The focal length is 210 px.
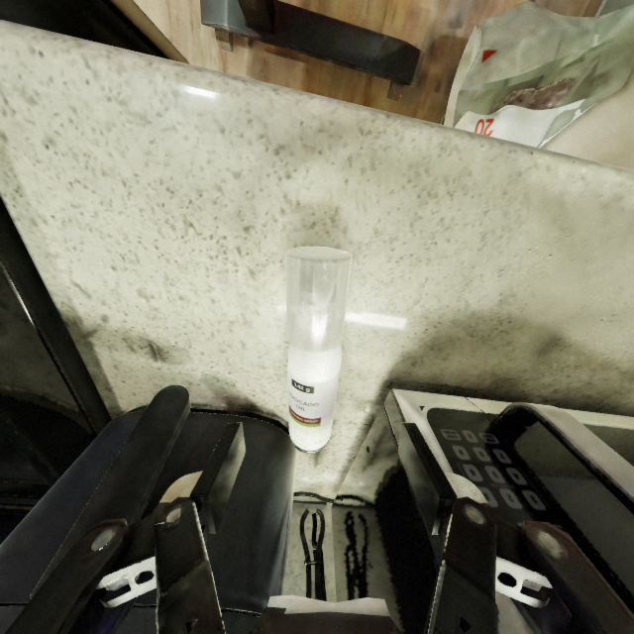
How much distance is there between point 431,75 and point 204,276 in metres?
1.097

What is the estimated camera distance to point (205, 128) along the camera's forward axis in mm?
142

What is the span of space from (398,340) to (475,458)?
0.378ft

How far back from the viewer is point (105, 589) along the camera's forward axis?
6.4cm

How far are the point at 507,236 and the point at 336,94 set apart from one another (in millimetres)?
938

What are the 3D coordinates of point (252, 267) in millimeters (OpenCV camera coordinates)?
(-59, -45, 190)

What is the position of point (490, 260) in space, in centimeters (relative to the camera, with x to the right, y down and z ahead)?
(15.8, -5.2, 18.8)

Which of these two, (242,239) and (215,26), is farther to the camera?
(215,26)

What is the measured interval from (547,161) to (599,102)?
2.367 ft

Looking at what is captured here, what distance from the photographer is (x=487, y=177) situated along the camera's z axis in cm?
15.8

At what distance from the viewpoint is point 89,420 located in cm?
26.5

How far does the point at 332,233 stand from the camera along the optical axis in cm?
17.6

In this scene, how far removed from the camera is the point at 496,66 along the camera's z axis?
0.534 metres

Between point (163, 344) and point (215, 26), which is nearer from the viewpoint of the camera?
point (163, 344)

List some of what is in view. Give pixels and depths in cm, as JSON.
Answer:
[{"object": "cooking oil bottle", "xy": [316, 363], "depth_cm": 17.6}]

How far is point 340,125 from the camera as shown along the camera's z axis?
14.2cm

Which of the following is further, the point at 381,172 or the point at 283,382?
the point at 283,382

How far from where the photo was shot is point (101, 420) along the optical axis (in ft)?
0.935
